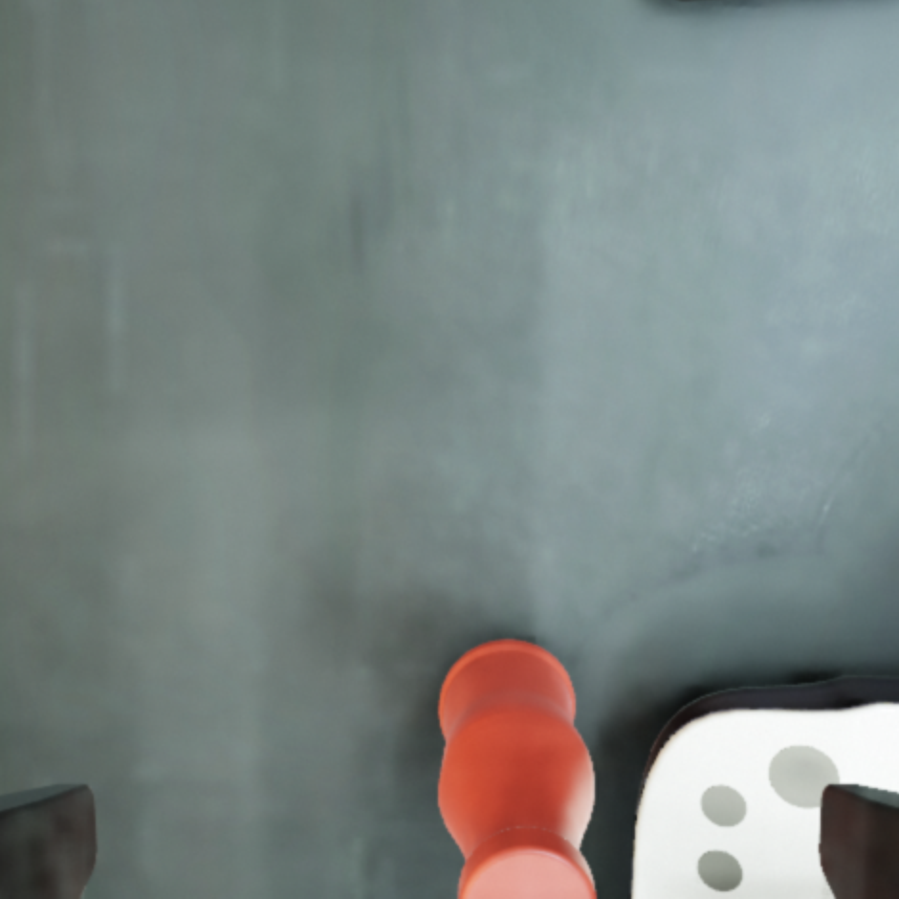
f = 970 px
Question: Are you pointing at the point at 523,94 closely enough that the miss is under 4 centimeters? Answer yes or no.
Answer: no

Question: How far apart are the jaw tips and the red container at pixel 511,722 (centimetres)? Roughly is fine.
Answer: Distance is 6 centimeters.

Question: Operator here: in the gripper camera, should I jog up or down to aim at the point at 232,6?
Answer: That's a move up.

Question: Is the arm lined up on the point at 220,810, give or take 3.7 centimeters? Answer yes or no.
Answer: no

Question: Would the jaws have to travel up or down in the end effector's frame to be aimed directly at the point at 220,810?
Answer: To aim directly at the point at 220,810, the end effector must shift, in its own frame, down.

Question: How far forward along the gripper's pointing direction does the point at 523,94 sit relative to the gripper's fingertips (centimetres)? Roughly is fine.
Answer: 9 centimeters from the fingertips.

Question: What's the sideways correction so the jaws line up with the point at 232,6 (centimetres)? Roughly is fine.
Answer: 5 centimeters left to line up with the point at 232,6.

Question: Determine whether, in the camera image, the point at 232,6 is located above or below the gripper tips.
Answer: In the camera image, the point at 232,6 is above the gripper tips.

